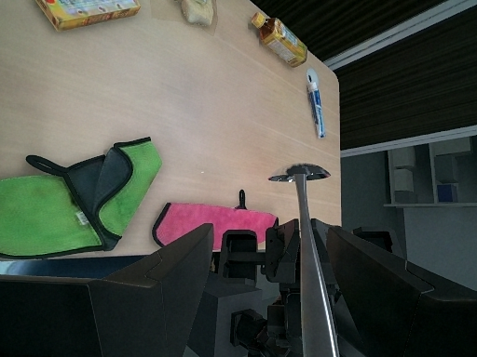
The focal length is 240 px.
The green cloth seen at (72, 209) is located 14.3 inches from the end effector's fingertips.
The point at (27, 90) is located 17.1 inches from the end effector's fingertips.
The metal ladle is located 2.9 inches from the end effector's fingertips.
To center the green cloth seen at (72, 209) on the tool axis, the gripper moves 10.8 inches left and 3.6 inches down.
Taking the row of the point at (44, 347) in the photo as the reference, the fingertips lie above it.
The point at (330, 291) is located 7.3 inches from the end effector's fingertips.
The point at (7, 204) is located 14.7 inches from the end effector's fingertips.
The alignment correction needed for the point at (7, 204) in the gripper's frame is 12.8 inches left and 2.6 inches down.
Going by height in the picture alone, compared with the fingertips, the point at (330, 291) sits lower.
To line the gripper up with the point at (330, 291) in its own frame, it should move 2.9 inches right and 5.0 inches down.
